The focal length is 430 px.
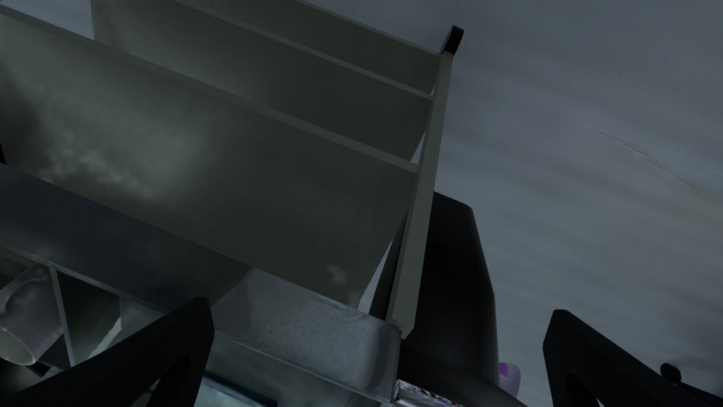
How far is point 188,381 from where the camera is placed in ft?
0.343

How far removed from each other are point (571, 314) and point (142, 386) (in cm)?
9.6

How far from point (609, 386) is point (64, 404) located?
9.4 centimetres

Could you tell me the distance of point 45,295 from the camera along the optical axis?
0.489 metres

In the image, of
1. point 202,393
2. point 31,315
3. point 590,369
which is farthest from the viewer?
point 202,393

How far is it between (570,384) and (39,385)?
106mm

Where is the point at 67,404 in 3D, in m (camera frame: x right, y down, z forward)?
(-0.046, 0.031, 0.067)

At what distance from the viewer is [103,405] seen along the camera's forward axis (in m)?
0.074

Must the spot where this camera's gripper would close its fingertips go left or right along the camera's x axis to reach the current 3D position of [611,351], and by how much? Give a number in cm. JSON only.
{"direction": "right", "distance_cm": 4.6}

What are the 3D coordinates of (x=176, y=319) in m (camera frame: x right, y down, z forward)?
(-0.042, 0.026, 0.099)

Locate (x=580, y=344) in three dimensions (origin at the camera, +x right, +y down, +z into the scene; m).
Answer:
(0.047, 0.030, 0.093)

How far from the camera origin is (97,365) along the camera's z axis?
7.8 cm

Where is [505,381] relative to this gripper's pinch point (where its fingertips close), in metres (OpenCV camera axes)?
(0.286, 0.325, 0.751)

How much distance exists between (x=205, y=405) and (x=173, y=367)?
573 millimetres

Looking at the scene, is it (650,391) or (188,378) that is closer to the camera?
(650,391)

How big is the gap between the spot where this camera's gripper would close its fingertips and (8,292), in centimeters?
50.3

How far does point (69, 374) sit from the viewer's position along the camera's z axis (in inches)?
2.96

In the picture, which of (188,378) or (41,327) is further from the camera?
(41,327)

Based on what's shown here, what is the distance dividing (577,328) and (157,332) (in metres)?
0.092

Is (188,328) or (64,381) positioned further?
(188,328)

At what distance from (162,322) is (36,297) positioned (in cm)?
50.7

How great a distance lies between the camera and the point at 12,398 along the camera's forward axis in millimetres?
68

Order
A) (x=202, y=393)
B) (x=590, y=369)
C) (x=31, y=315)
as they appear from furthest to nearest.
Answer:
(x=202, y=393)
(x=31, y=315)
(x=590, y=369)

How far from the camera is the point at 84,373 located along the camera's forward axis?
0.075m

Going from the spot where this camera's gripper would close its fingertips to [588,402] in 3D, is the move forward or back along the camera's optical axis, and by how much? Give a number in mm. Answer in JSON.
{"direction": "back", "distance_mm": 18}

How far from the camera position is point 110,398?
0.250 ft

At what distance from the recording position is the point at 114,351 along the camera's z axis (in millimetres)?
83
